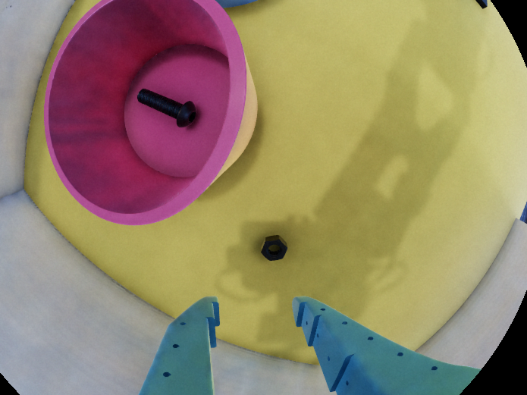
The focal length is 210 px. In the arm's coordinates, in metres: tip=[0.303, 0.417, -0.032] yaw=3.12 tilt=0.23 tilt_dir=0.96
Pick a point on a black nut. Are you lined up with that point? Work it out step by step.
Black nut: pixel (276, 255)
Going straight down, the gripper lands at: (258, 242)
Offset right in the image: about 0.011 m
Offset up in the image: about -0.005 m
Image right, in the arm's axes = (cos(yaw), sin(yaw)) = (cos(3.12), sin(3.12)) = (-1.000, 0.022)
Image up, in the arm's axes = (-sin(yaw), cos(yaw)) = (-0.022, -1.000)
Move = offset right * image right + offset up * image up = 0.011 * (-1.000, 0.022) + (-0.005) * (-0.022, -1.000) = (-0.011, 0.005) m
New position = tip + move = (0.303, 0.417) + (-0.011, 0.005) = (0.292, 0.422) m
Length of the move = sqrt((-0.011)^2 + 0.005^2) = 0.012 m
Lined up (within 0.02 m)? 0.012 < 0.02, so yes
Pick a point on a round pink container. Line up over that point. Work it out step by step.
Round pink container: pixel (161, 36)
Going straight down, the gripper lands at: (258, 242)
Offset right in the image: about -0.045 m
Offset up in the image: about 0.111 m
Image right, in the arm's axes = (cos(yaw), sin(yaw)) = (cos(3.12), sin(3.12)) = (-1.000, 0.022)
Image up, in the arm's axes = (-sin(yaw), cos(yaw)) = (-0.022, -1.000)
Move = offset right * image right + offset up * image up = -0.045 * (-1.000, 0.022) + 0.111 * (-0.022, -1.000) = (0.043, -0.112) m
New position = tip + move = (0.303, 0.417) + (0.043, -0.112) = (0.346, 0.305) m
Length of the move = sqrt(0.043^2 + (-0.112)^2) = 0.120 m
Lined up already (within 0.02 m)? 0.120 >= 0.02, so no
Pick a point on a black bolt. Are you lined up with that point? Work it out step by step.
Black bolt: pixel (176, 112)
Going straight down, the gripper lands at: (258, 242)
Offset right in the image: about -0.038 m
Offset up in the image: about 0.072 m
Image right, in the arm's axes = (cos(yaw), sin(yaw)) = (cos(3.12), sin(3.12)) = (-1.000, 0.022)
Image up, in the arm's axes = (-sin(yaw), cos(yaw)) = (-0.022, -1.000)
Move = offset right * image right + offset up * image up = -0.038 * (-1.000, 0.022) + 0.072 * (-0.022, -1.000) = (0.036, -0.073) m
New position = tip + move = (0.303, 0.417) + (0.036, -0.073) = (0.339, 0.344) m
Length of the move = sqrt(0.036^2 + (-0.073)^2) = 0.081 m
Lined up (within 0.02 m)? 0.081 >= 0.02, so no
